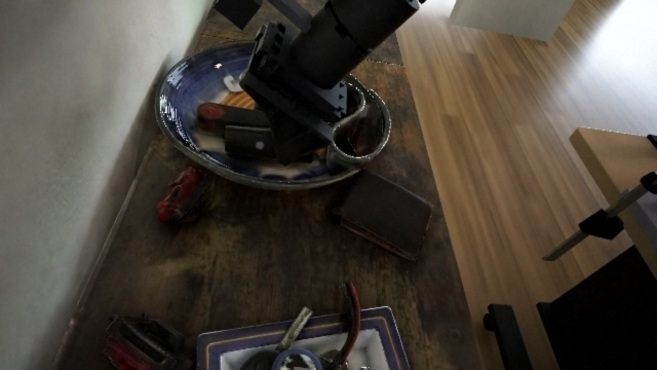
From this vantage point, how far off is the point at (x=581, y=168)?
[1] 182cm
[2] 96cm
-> 1
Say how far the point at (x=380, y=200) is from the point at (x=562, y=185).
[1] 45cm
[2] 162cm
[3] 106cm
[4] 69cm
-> 2
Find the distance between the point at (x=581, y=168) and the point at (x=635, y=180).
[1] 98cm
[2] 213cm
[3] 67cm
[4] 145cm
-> 4
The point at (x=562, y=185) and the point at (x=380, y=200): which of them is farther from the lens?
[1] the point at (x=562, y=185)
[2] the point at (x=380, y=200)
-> 1
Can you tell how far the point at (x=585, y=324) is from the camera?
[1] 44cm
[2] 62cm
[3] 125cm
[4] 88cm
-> 4
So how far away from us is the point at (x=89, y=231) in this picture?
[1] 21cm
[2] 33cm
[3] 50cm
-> 2
